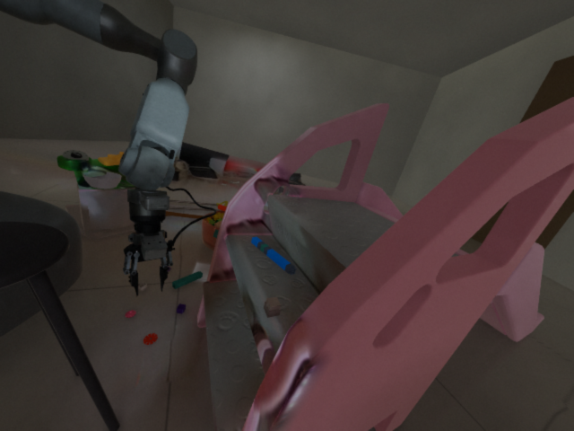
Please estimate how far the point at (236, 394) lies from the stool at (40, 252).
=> 35.1 centimetres.
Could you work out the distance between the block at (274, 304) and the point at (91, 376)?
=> 32.5 centimetres.
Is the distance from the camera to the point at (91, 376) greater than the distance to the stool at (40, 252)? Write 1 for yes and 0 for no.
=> 1
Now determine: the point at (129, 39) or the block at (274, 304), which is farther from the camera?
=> The point at (129, 39).
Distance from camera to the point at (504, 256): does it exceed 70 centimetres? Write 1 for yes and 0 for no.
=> 0
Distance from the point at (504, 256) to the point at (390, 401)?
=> 31.9 centimetres.
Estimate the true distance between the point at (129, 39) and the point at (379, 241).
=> 75.1 centimetres.
